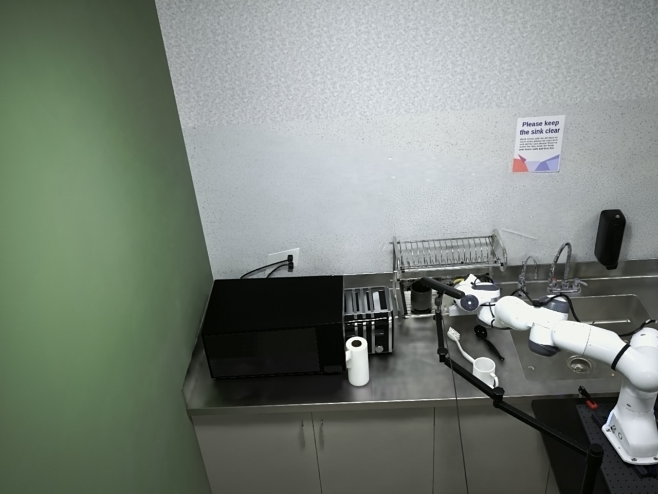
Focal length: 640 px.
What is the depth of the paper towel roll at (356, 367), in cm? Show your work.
Real span ≈ 20.8 cm
Opposite edges: (355, 336), (358, 385)
Apparent span = √((358 - 355)² + (385 - 336)²) = 49 px
Depth = focal length · real span / apparent span = 640 · 20.8 / 49 = 271.7 cm
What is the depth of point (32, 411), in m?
1.433
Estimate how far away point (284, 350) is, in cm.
261.9
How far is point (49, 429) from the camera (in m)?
1.501
